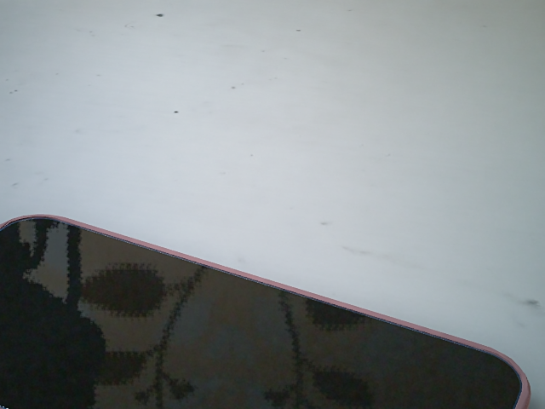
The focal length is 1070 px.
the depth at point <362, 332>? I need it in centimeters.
26.2 cm

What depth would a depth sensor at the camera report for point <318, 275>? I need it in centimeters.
30.2 cm

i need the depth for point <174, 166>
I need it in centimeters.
35.0 cm

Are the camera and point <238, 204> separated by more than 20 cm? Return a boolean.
true

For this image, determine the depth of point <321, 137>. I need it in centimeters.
37.2 cm

